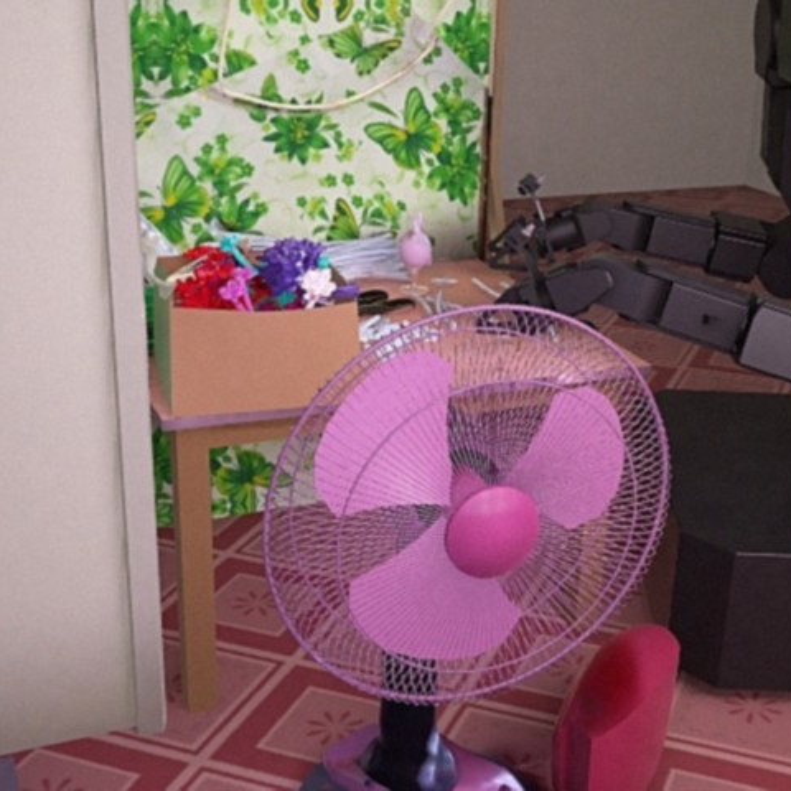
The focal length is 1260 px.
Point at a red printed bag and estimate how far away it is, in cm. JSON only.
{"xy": [613, 752], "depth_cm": 143.2}
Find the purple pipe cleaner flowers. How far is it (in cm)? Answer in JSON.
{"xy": [282, 257], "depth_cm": 148.7}
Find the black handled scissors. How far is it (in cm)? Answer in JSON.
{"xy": [369, 305], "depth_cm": 192.4}
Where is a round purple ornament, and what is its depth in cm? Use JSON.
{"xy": [416, 252], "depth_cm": 199.5}
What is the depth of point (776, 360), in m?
1.553
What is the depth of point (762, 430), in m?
2.041
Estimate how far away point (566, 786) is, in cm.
150.9
